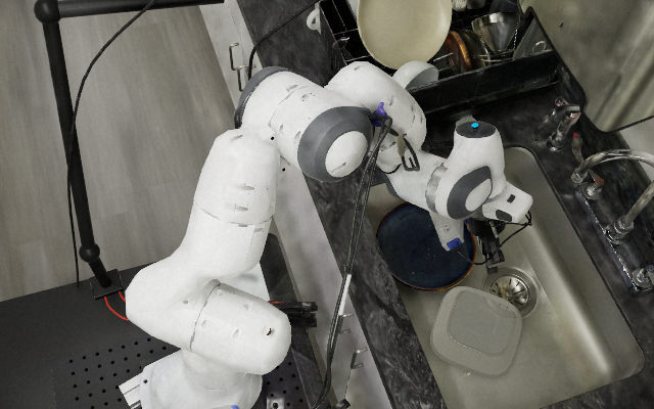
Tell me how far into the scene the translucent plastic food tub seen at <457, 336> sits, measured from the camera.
Looks like 152 centimetres.
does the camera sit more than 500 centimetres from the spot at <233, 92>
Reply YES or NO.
NO
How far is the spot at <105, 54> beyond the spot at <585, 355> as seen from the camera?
Close to 125 centimetres.
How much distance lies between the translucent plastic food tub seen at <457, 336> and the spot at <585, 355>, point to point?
It comes to 28 centimetres.
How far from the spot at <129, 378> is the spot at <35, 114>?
152 centimetres
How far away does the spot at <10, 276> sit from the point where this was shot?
I'd say 237 centimetres.
